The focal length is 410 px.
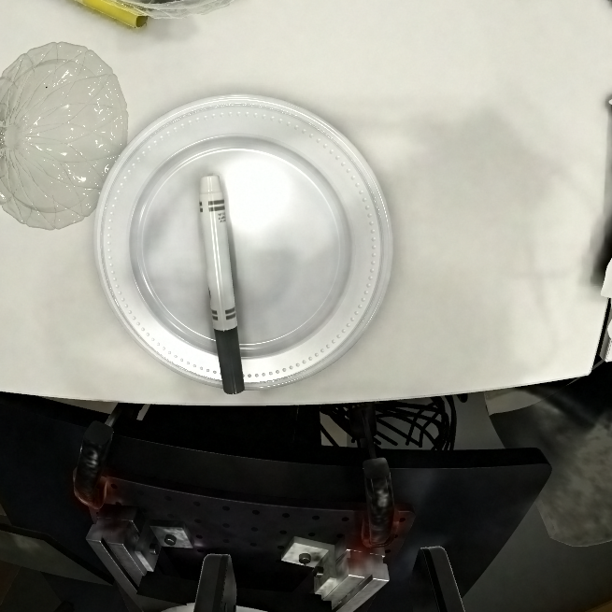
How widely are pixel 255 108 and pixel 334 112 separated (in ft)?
0.151

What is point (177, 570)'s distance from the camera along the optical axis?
0.356 m

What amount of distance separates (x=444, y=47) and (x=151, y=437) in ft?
1.158

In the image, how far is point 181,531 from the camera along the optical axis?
31.5cm

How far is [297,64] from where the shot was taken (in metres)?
0.206

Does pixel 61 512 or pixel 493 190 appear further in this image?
pixel 61 512

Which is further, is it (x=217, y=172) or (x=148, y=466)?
(x=148, y=466)

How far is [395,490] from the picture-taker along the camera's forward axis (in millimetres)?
319

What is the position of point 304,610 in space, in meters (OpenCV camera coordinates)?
(0.000, 0.267, 0.287)

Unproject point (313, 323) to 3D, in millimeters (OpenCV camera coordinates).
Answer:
(5, 12, 264)

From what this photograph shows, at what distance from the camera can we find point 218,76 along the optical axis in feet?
0.682

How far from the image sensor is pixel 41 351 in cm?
27.8

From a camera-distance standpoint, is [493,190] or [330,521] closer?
[493,190]

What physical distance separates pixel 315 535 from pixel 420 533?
0.106 meters

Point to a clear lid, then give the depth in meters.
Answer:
[49,136], 0.192 meters

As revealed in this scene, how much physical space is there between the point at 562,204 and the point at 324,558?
0.349 metres

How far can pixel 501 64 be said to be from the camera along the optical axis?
0.203m

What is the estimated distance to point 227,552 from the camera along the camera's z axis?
33.9 centimetres
